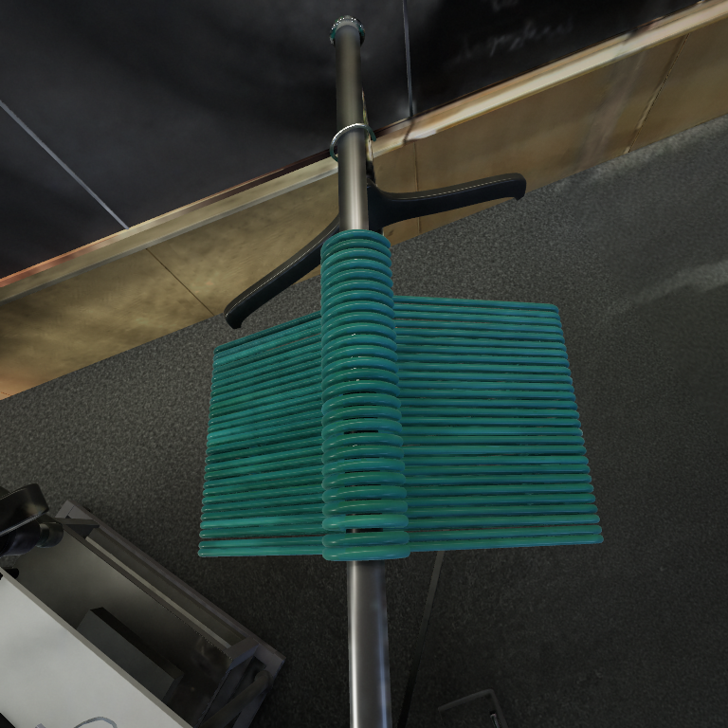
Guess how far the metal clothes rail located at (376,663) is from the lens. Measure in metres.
0.29 m
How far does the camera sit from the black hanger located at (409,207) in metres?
0.55 m
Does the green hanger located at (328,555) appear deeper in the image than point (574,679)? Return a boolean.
false
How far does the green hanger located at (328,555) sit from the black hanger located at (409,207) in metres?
0.39 m
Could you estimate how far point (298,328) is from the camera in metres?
0.52 m
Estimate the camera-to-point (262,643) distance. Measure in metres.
1.70 m
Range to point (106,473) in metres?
2.07 m
